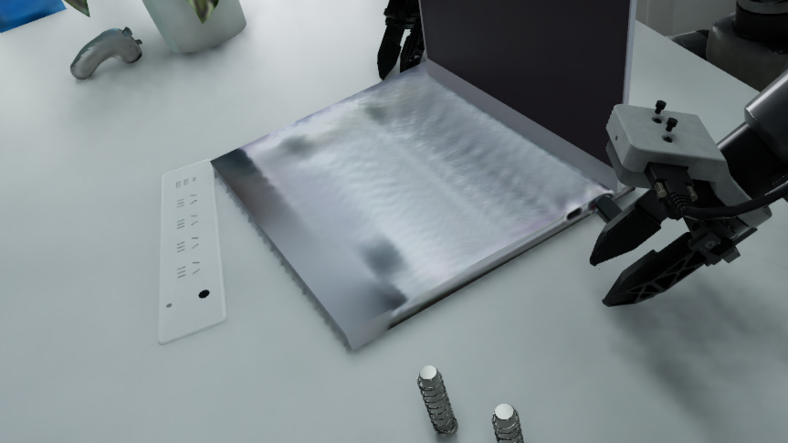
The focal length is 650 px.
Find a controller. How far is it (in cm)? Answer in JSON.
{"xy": [126, 45], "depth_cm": 105.2}
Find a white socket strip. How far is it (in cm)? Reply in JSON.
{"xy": [191, 216], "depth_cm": 68.3}
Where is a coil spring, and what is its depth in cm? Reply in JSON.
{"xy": [520, 429], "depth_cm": 37.1}
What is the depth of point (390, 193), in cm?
61.7
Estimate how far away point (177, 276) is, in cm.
60.8
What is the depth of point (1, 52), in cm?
124.7
